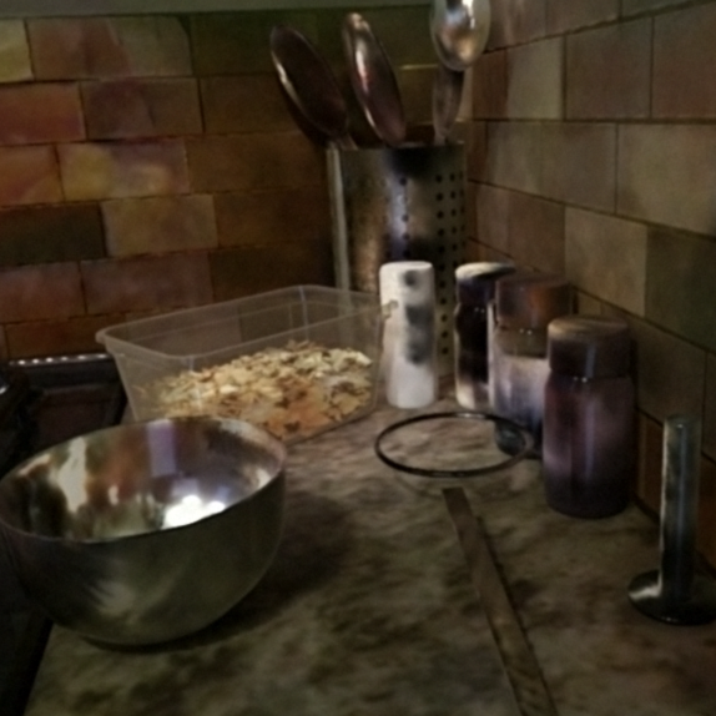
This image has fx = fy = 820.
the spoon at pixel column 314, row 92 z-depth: 60.1 centimeters.
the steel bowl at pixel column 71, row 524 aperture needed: 10.9 centimeters.
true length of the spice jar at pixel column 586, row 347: 10.4 centimeters.
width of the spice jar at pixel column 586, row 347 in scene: 4.5 centimeters.
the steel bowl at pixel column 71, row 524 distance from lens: 39.0 centimeters.
